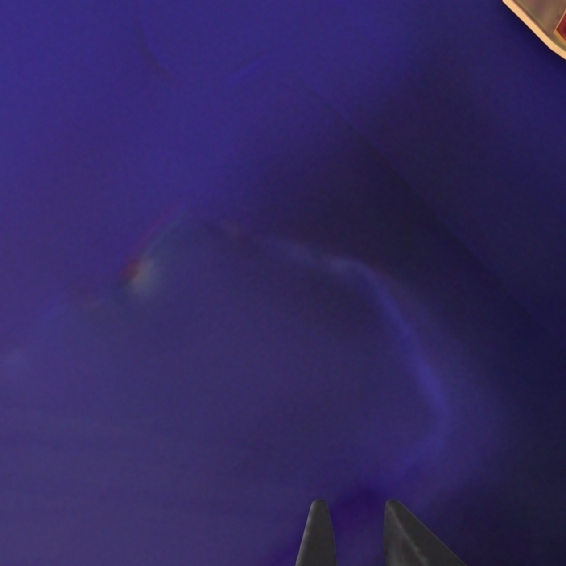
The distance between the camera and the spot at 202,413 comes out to 172 millimeters.
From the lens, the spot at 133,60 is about 202 millimeters away.
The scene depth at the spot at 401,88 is 215 millimeters.
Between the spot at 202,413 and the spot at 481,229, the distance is 137 millimeters.
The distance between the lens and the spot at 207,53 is 207 millimeters.
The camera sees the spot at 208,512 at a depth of 165 millimeters.
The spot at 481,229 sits 204 millimeters from the camera.
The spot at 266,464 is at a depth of 171 millimeters.
